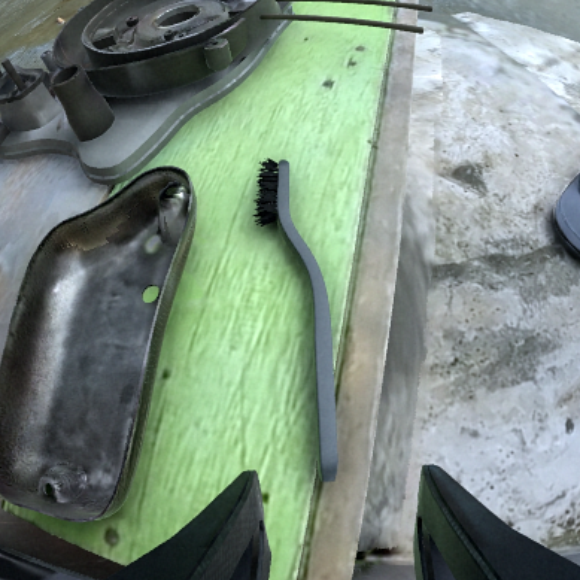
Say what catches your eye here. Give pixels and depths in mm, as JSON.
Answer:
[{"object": "small wire brush", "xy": [321, 354], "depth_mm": 183}]

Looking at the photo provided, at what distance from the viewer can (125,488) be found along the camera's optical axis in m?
0.154

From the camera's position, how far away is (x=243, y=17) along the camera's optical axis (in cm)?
26.9

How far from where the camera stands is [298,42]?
0.325 metres

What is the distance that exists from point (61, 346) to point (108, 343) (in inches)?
1.17

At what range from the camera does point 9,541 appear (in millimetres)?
176

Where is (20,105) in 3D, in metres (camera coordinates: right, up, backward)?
(-0.212, 0.147, -0.271)

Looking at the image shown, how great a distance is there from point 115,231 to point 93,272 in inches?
1.06

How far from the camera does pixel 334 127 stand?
10.51 inches

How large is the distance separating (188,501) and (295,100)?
25.9cm

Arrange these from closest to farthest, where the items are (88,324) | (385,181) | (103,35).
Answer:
(88,324) < (385,181) < (103,35)

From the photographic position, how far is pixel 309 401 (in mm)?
188

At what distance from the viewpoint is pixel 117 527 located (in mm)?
169

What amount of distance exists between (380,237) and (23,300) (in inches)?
7.77

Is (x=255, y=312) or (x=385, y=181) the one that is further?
(x=385, y=181)

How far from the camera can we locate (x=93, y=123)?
0.859ft

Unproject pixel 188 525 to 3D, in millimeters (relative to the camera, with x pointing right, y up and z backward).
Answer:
(-18, -40, -65)

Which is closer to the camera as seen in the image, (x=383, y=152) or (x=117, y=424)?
(x=117, y=424)
